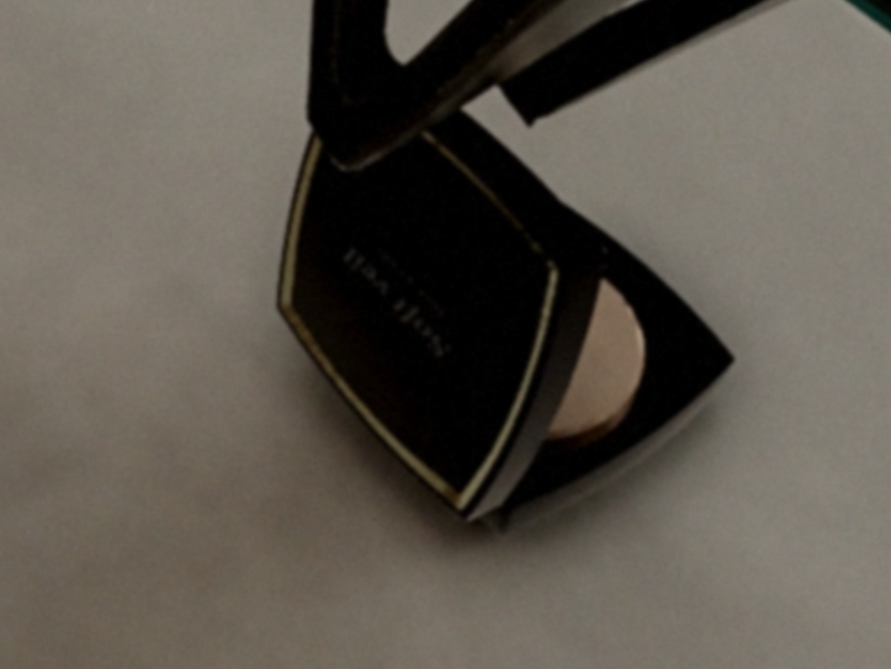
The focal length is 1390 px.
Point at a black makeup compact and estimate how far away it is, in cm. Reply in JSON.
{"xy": [530, 317], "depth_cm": 22.3}
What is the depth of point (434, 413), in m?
0.248
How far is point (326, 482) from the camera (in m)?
0.277
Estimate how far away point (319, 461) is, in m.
0.280
